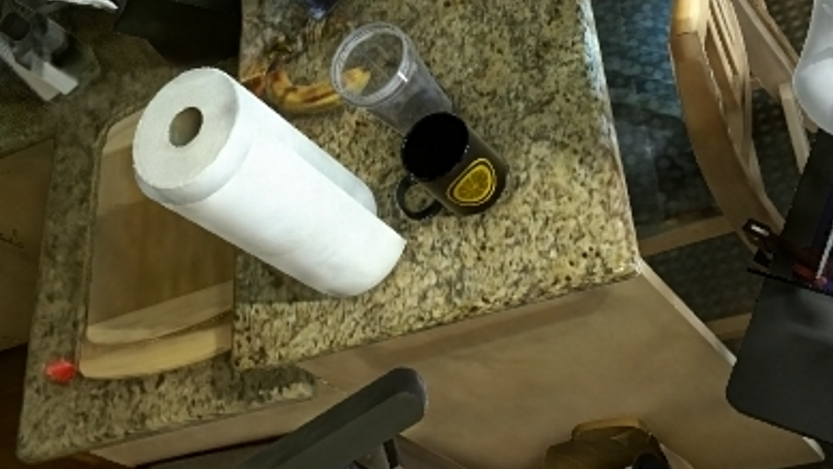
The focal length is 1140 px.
Operator: I'd like to know which is nearer the camera: the wooden cutting board at pixel [120, 360] or the black mug.
a: the wooden cutting board b: the black mug
Robot: b: the black mug
Operator: Would you say the black mug is wider than 0.57 ft?
a: Yes b: No
Robot: b: No
Operator: please estimate depth for the white paper towel roll at pixel [270, 193]
a: 3.8 ft b: 5.4 ft
Robot: a: 3.8 ft
Operator: Estimate the physical length of the white paper towel roll at pixel [270, 193] from the picture.
a: 1.1 ft b: 0.3 ft c: 0.5 ft
Robot: a: 1.1 ft
Operator: the white paper towel roll at pixel [270, 193] how wide
a: 1.2 ft b: 1.9 ft c: 0.8 ft d: 0.5 ft
Robot: d: 0.5 ft
